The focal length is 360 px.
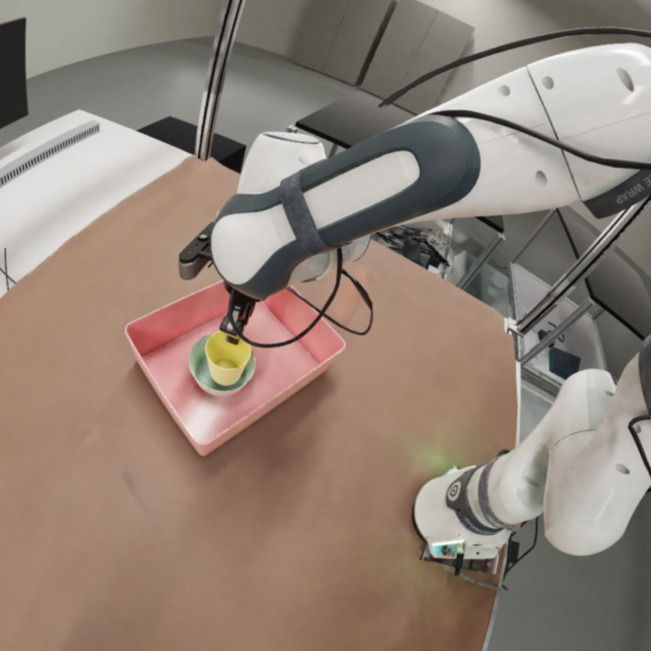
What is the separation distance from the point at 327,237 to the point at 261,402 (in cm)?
45.5

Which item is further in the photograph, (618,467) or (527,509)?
(527,509)

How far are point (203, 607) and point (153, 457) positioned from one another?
255 mm

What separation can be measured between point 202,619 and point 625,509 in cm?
56.5

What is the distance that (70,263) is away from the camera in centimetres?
65.4

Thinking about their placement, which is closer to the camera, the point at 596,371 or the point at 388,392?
the point at 596,371

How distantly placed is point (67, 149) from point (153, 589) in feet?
4.20

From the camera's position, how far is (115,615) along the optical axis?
338 mm

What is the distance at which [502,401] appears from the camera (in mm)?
825

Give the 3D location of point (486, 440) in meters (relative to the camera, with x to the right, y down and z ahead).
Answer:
(0.370, 0.270, 0.738)

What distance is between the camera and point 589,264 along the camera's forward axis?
2.510ft

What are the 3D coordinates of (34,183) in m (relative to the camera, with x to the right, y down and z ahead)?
(-0.888, -0.412, 0.762)

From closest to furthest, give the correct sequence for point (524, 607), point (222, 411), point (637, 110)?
point (637, 110)
point (222, 411)
point (524, 607)

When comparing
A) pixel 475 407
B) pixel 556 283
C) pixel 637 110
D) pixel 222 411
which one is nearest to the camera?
pixel 637 110

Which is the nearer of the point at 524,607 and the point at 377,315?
the point at 377,315

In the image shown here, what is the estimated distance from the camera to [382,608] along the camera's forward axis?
464 mm

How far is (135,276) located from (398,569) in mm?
785

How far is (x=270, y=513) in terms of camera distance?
20.56 inches

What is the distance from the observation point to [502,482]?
0.41 m

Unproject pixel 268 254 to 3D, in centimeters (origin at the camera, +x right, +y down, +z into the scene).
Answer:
(-4.6, -5.7, 27.8)

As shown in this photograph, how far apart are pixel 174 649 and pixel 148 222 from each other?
0.90 metres

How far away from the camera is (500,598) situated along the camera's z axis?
1.14 m

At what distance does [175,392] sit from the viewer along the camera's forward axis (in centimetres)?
59.0
